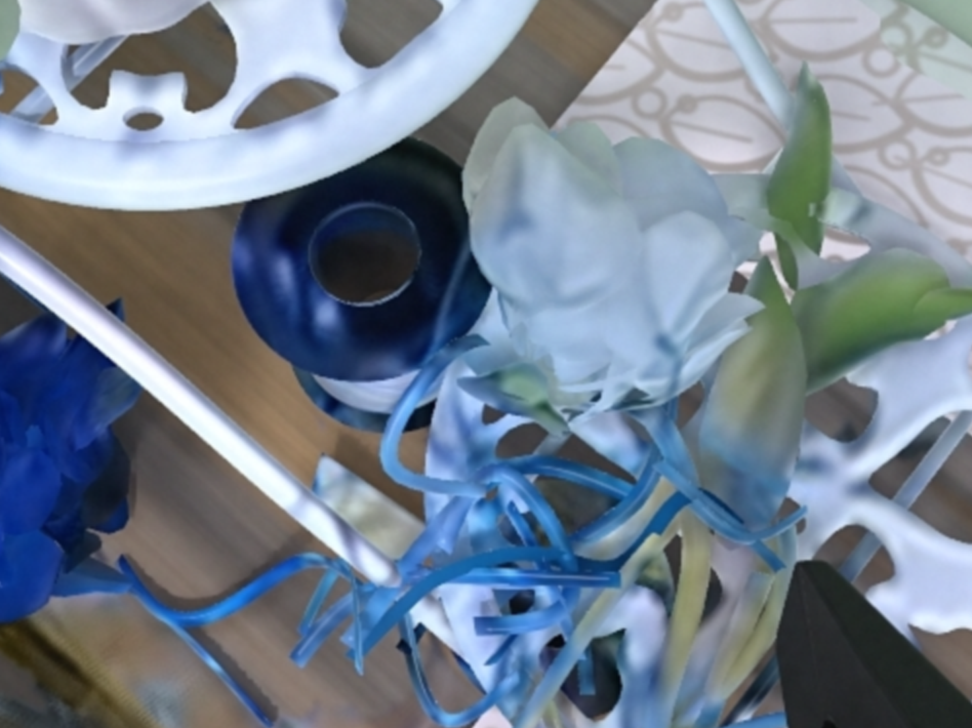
How far to the side of the end effector does the pale blue flower seen at [621, 336] lie? Answer in meters. No need to be exact. -> right 0.05 m
gap between jaw tips and the spot at pixel [445, 297]? Answer in meters. No need to be exact. -> 0.22 m
How far forward of the tool tip is the thin blue ribbon seen at [463, 565], along the tool axis? Answer in meters. No need to be exact. -> 0.14 m
